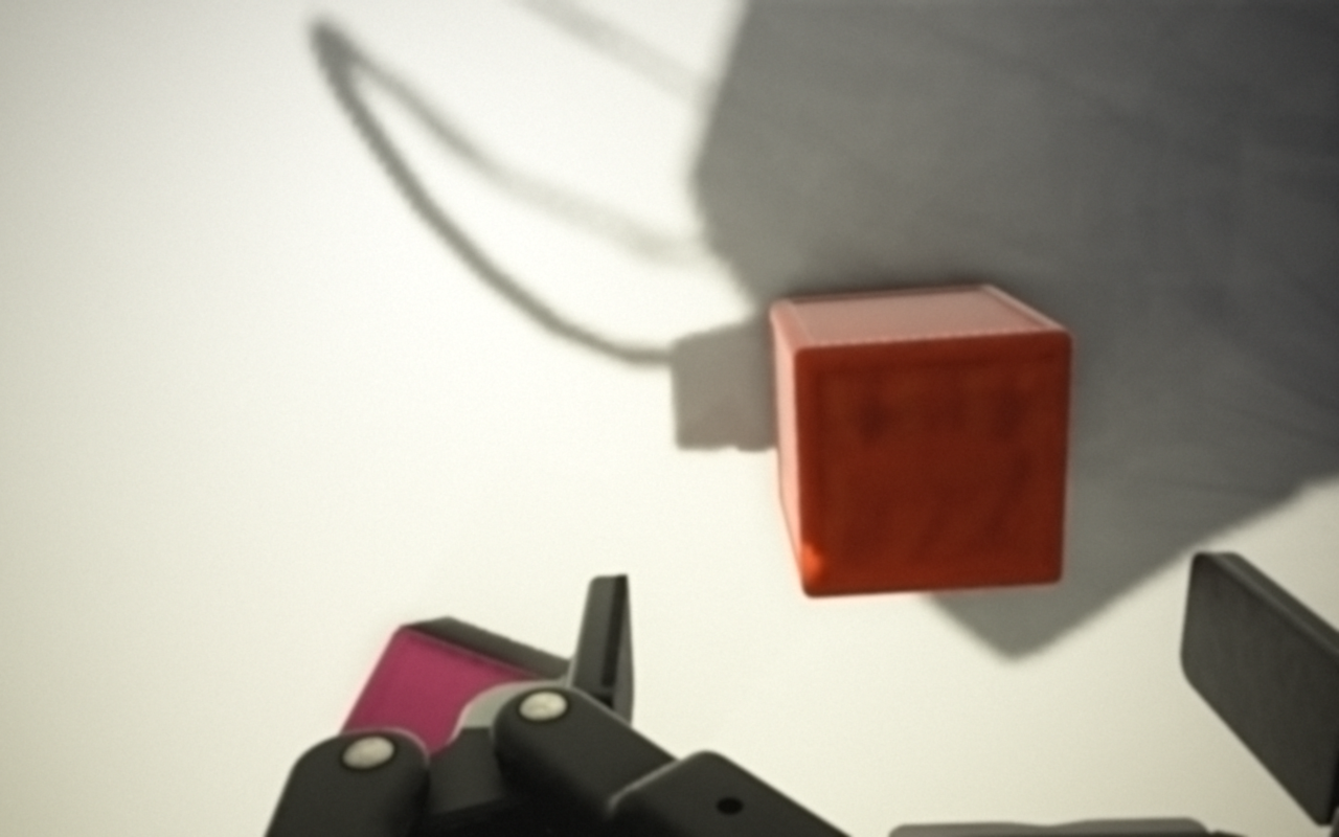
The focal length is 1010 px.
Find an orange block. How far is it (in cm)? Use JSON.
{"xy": [876, 415], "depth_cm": 19.2}
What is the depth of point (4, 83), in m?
0.226
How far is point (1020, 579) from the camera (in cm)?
20.1
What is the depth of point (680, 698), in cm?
27.1
